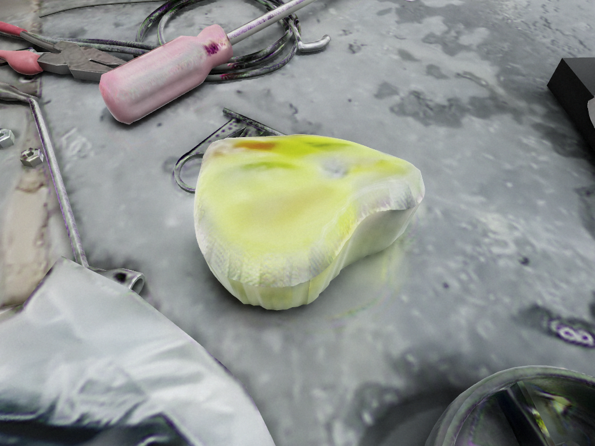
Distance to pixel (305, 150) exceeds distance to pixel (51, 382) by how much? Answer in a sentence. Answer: How much farther pixel (305, 150) is than pixel (51, 382) from the camera: 55 mm.
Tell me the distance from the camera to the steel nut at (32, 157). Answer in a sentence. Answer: In this image, the depth of the steel nut at (32, 157) is roughly 274 mm.
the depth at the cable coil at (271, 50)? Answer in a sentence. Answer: The distance from the camera to the cable coil at (271, 50) is 349 mm.
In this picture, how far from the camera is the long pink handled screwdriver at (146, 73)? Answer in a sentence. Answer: The long pink handled screwdriver at (146, 73) lies at roughly 294 mm from the camera.
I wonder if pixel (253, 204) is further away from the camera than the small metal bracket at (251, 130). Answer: no
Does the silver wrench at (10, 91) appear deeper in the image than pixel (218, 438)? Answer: yes
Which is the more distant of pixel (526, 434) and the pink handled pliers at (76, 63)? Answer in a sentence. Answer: Comparing how far pixel (526, 434) and the pink handled pliers at (76, 63) are from the camera, the farther is the pink handled pliers at (76, 63).
